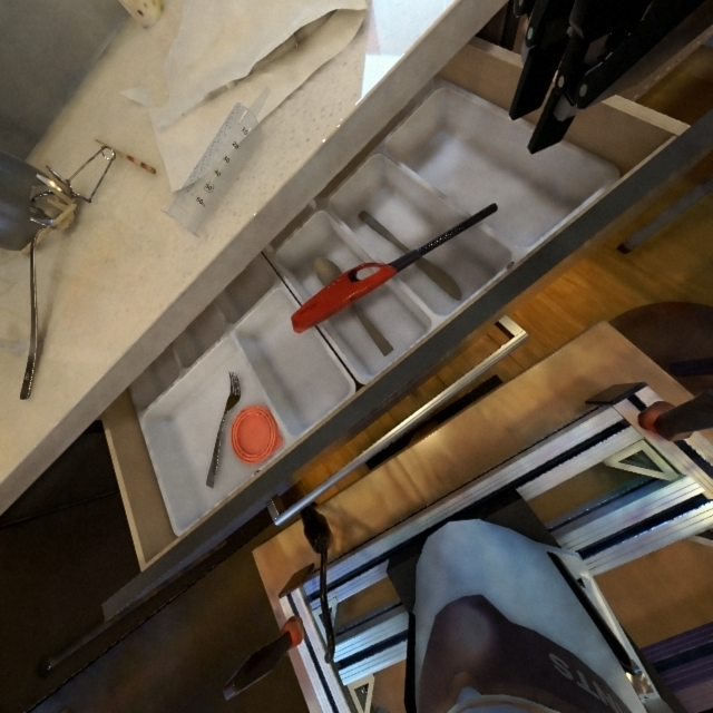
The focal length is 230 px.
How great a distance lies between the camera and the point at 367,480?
334mm

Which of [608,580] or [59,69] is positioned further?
[59,69]

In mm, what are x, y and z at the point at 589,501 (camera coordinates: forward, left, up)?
(250, -254, -158)

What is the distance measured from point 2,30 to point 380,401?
883 mm

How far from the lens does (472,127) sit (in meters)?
0.335

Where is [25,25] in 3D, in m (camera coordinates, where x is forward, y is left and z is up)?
(0.399, 0.574, 0.574)

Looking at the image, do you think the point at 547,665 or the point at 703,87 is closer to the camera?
the point at 547,665

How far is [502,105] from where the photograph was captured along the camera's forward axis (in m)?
0.294

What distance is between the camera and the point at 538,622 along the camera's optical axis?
14.7cm

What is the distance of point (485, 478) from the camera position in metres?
0.264

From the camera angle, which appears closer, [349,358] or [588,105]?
[588,105]

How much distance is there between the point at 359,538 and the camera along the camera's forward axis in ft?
1.066

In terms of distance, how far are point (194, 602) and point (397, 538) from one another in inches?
24.35

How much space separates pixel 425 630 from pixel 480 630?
0.069 metres

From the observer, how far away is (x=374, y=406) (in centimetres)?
21.4

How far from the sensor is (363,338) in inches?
14.12

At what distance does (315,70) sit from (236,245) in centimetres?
21.0
